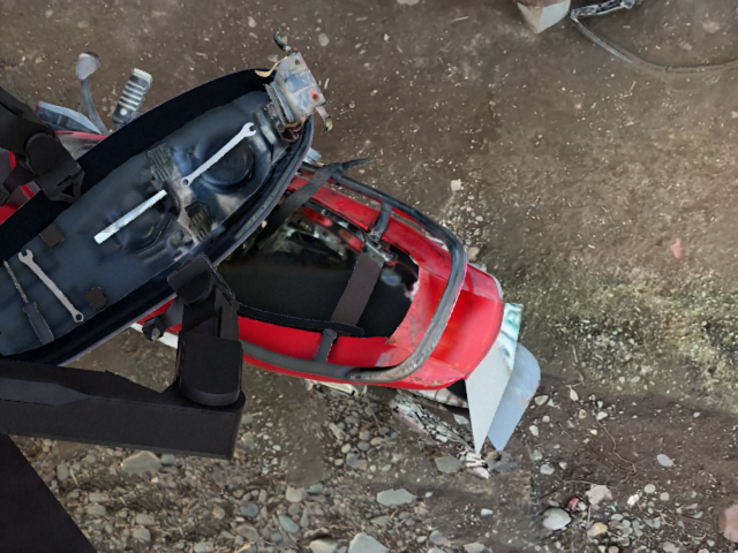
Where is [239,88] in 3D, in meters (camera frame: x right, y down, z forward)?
(-0.200, -0.291, 3.961)

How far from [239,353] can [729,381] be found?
137.9 centimetres

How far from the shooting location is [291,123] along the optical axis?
3.922 m

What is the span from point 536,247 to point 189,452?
1.446 m

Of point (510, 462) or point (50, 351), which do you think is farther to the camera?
point (510, 462)

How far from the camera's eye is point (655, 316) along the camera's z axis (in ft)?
15.259

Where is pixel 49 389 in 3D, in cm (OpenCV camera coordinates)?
(-41.8, 14.8, 334.8)

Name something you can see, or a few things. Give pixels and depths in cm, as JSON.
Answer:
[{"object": "silver bar", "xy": [117, 224], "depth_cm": 397.7}, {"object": "dark screwdriver", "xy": [36, 316], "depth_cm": 395.0}, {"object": "dark grey strap", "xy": [283, 213], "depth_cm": 395.1}, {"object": "silver open end wrench", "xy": [246, 134], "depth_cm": 395.9}]

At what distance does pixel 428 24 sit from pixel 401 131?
0.829 feet

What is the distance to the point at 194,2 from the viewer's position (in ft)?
16.358

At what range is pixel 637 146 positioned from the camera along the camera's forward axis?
4.822 metres

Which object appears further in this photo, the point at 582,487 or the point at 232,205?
the point at 582,487

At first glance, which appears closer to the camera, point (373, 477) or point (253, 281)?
point (253, 281)

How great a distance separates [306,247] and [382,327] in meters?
0.191

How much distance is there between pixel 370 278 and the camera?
12.876ft

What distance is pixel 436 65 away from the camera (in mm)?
4923

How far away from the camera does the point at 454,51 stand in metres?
4.938

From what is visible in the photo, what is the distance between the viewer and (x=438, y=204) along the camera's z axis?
4.767m
